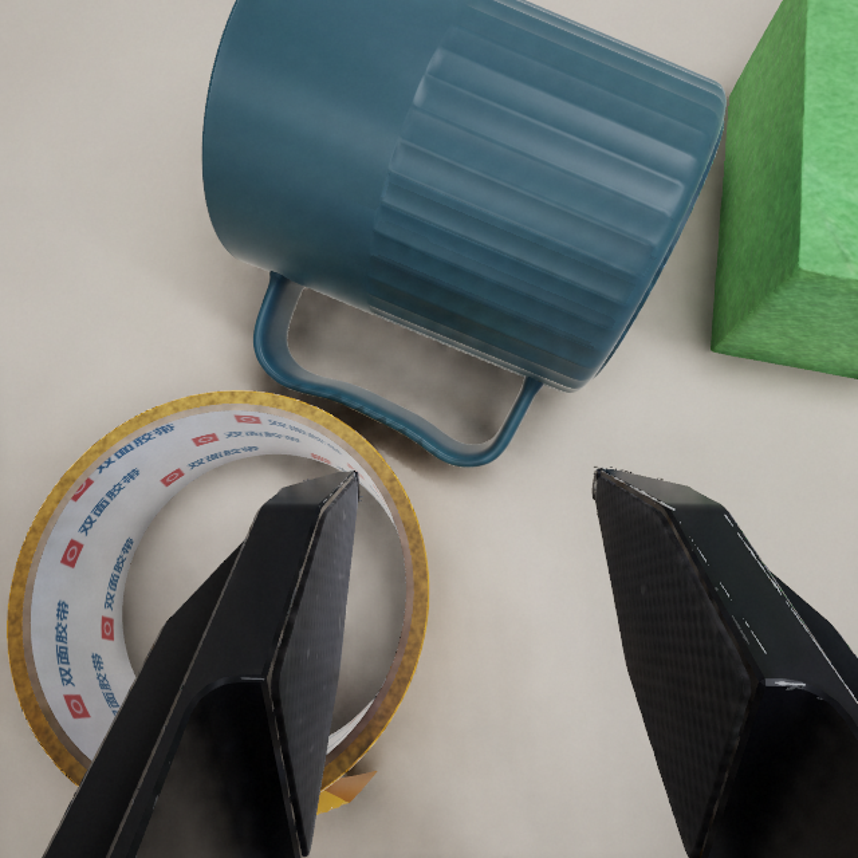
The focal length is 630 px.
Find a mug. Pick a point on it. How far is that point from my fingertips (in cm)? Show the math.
Where the fingertips would meet: at (466, 480), depth: about 10.5 cm
Mug: at (402, 187), depth: about 12.5 cm
Ahead = object depth - fingertip depth = 12.5 - 10.5 = 2.0 cm
Right of the fingertips: about -1.1 cm
Down from the fingertips: about -5.6 cm
Distance = sqrt(ahead^2 + right^2 + down^2) = sqrt(2.0^2 + (-1.1)^2 + (-5.6)^2) = 6.0 cm
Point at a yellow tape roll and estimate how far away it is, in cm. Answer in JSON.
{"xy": [55, 684], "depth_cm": 12.9}
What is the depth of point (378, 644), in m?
0.17
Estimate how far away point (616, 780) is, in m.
0.16
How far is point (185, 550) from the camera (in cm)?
17.2
